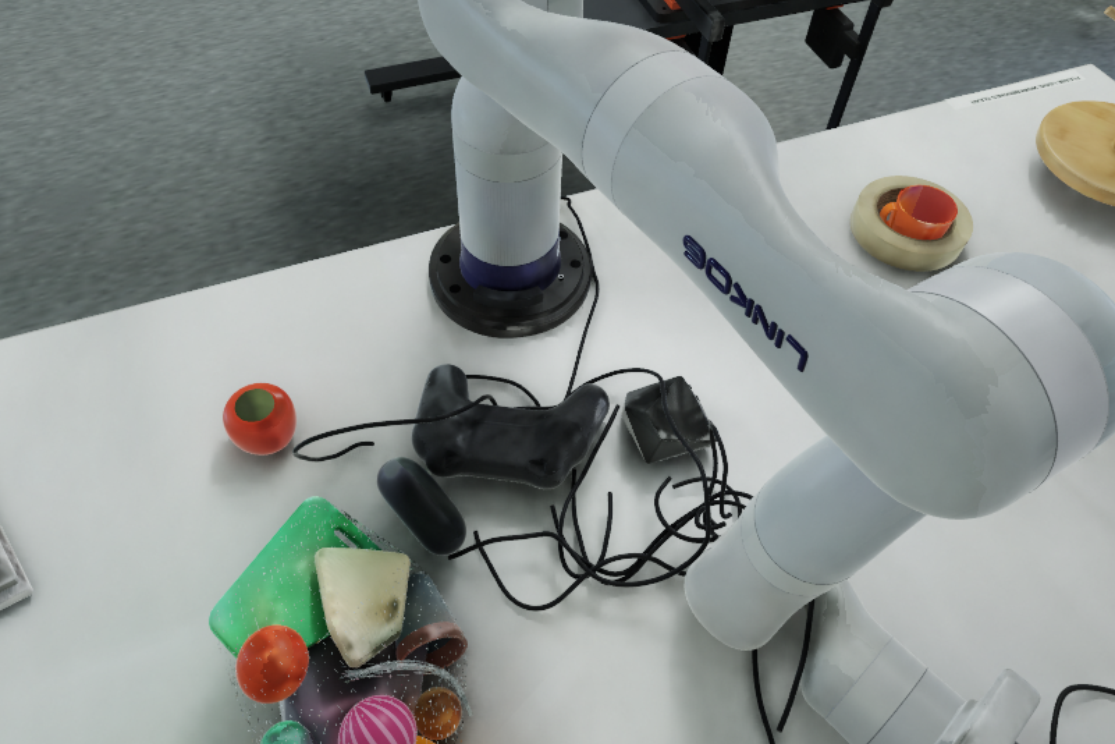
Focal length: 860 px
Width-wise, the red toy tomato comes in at 5.7 cm.
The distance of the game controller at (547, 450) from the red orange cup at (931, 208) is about 49.9 cm.
